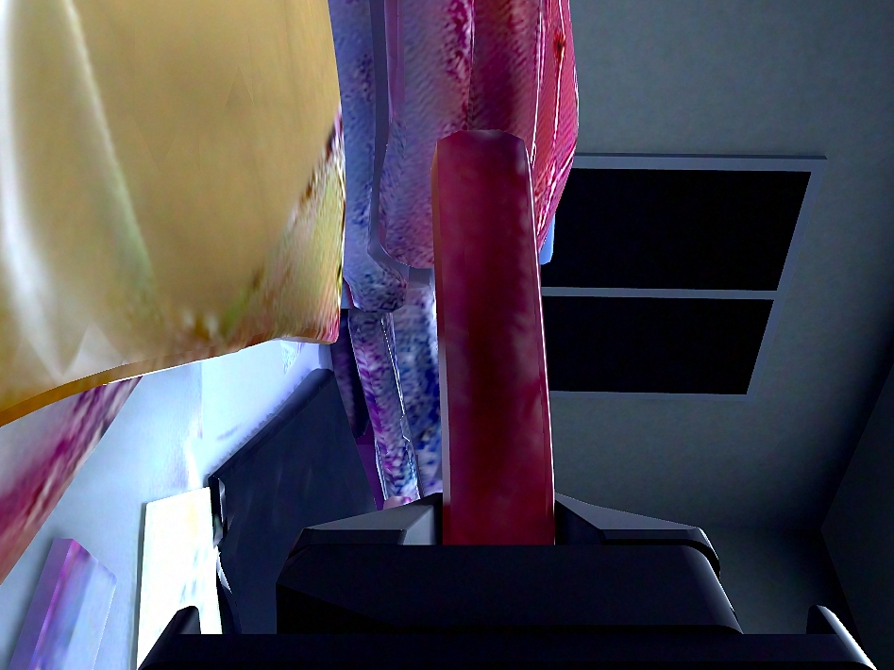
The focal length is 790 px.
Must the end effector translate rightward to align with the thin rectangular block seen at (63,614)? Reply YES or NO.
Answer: NO.
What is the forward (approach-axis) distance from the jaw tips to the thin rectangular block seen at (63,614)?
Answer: ~45 millimeters.
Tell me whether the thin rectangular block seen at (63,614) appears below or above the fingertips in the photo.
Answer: Below.
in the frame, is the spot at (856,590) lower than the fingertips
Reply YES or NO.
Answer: YES.
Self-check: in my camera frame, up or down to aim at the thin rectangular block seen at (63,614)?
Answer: Down.
